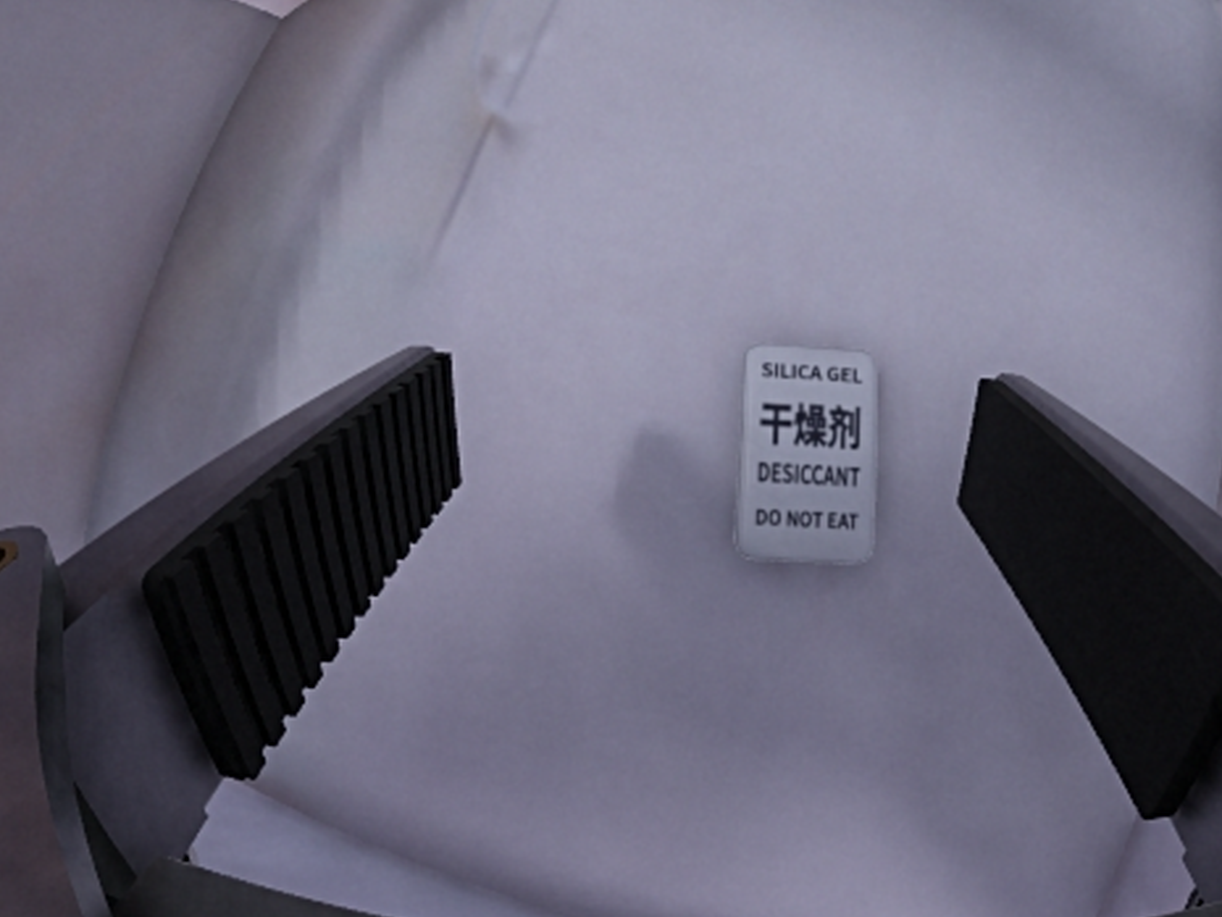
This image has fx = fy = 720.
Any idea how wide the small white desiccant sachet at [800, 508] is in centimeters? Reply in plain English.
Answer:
Probably around 2.8 centimeters.
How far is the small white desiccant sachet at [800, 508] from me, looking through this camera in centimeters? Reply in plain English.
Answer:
Somewhere near 14.3 centimeters.
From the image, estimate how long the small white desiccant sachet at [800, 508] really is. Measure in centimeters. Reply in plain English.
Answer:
Around 4.5 centimeters long.
